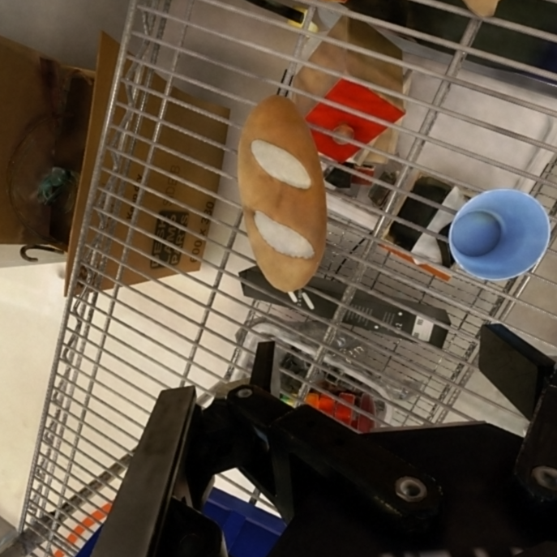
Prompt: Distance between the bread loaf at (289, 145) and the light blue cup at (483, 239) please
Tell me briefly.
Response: About 15.5cm.

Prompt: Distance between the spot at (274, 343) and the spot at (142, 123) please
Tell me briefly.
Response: About 80.7cm.

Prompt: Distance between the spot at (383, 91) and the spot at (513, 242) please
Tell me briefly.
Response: About 14.3cm.

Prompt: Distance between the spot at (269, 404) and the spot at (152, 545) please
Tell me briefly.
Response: About 4.6cm.

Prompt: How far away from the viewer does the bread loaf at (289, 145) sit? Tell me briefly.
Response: Depth: 25.7cm.

